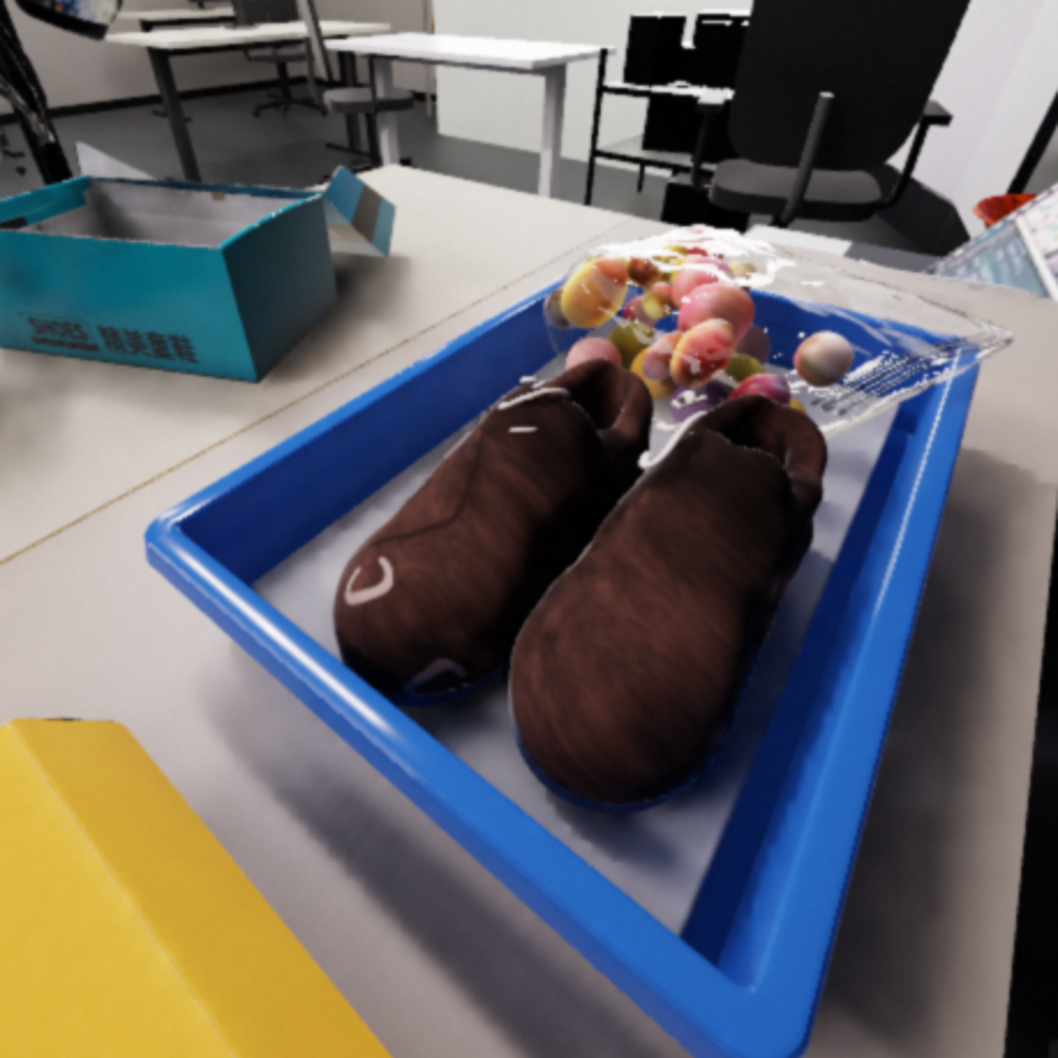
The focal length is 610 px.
Q1. How wide must the gripper open to fit around the brown shoe at pixel <677, 562>?
A1. 6.6 centimetres

Q2. Determine the length of the brown shoe at pixel <677, 562>.
A2. 17.0 centimetres

Q3. Quick one: depth of the brown shoe at pixel <677, 562>?
A3. 19.6 centimetres

